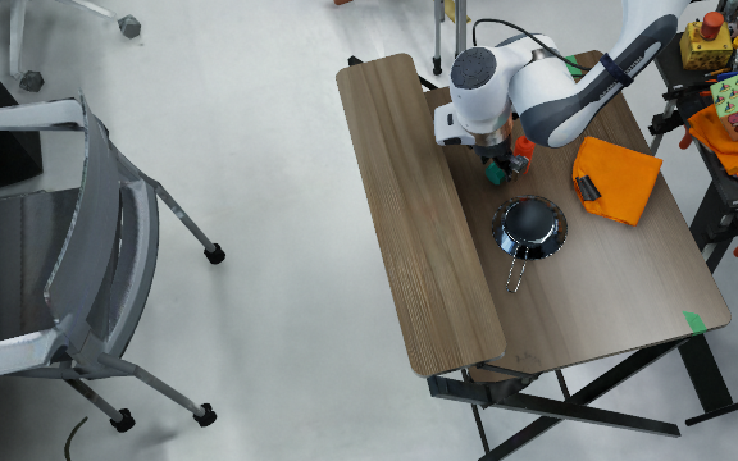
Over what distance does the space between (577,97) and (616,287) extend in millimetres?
396

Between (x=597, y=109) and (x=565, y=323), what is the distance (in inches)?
15.16

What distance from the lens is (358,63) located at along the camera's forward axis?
1507 millimetres

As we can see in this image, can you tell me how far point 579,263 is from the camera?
1374 millimetres

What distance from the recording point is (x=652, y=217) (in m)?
1.401

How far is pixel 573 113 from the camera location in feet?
3.650

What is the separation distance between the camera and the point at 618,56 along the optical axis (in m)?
1.072

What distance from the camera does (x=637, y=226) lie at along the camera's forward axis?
1.396m

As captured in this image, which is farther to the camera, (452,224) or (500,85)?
(452,224)

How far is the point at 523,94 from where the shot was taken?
3.780 ft

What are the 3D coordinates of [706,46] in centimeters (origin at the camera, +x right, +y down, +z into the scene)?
(63.7, -34.7, 146.1)

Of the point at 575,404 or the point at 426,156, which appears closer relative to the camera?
the point at 426,156

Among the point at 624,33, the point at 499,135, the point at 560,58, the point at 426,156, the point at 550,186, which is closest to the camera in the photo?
the point at 624,33

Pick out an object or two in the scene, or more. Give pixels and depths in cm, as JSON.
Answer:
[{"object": "steel pan", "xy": [536, 223], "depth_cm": 139.5}, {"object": "colourful cube", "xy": [730, 97], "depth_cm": 134.4}, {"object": "orange cloth", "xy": [607, 187], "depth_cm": 142.1}, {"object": "yellow emergency stop box", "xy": [716, 45], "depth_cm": 146.0}, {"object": "bar clamp", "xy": [669, 123], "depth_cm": 152.2}]

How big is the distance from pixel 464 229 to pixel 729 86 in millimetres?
541

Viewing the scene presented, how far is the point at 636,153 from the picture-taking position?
1447mm

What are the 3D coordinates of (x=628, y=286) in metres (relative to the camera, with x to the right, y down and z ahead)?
(0.450, 0.097, 1.342)

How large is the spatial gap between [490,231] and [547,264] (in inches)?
4.78
